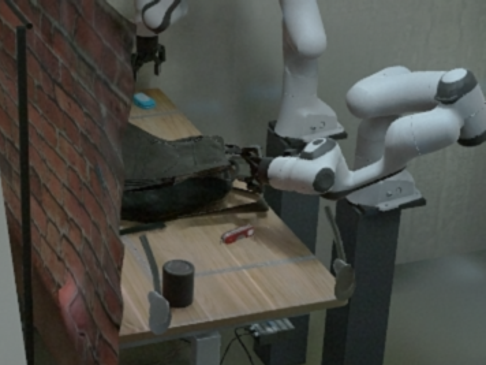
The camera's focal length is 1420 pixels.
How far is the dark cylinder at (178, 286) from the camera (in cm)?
365.1
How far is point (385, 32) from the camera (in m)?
5.134
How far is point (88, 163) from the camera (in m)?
3.355
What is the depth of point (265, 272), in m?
3.812
